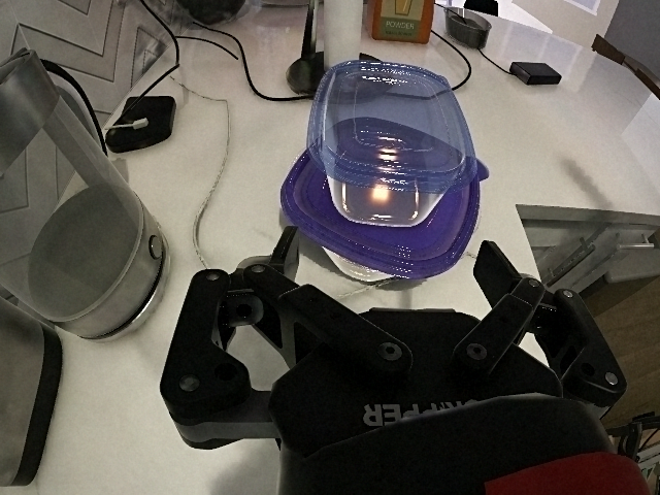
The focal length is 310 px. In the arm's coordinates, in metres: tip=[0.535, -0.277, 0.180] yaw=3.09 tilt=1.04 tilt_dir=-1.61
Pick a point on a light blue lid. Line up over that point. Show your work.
Light blue lid: at (386, 129)
Going straight down, the gripper lands at: (362, 312)
Gap right in the image ~ 0.005 m
Gap up in the image ~ 0.084 m
Image right, in the arm's axes = (cos(yaw), sin(yaw)) = (cos(3.09), sin(3.09)) = (-0.999, 0.052)
Image up, in the arm's axes = (-sin(yaw), cos(yaw)) = (-0.052, -0.999)
Move = gap right * image right + gap up * image up = 0.005 * (-0.999, 0.052) + 0.084 * (-0.052, -0.999) = (-0.009, -0.084) m
Goal = tip + move = (0.535, -0.277) + (-0.009, -0.084) = (0.526, -0.361) m
Length of the move = sqrt((-0.009)**2 + (-0.084)**2) = 0.084 m
Lined up to begin with (within 0.02 m)? 0.084 >= 0.02, so no
